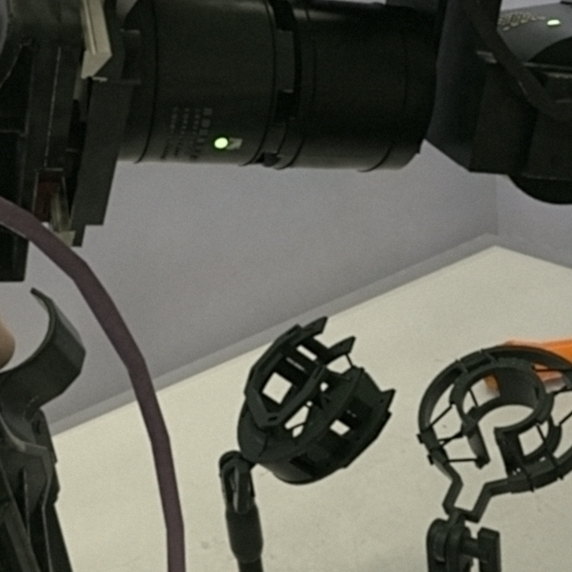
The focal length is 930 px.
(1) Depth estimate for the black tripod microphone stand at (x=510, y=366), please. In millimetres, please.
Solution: 520
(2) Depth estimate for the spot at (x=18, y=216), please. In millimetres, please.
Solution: 254
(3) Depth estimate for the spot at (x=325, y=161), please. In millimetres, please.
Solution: 309
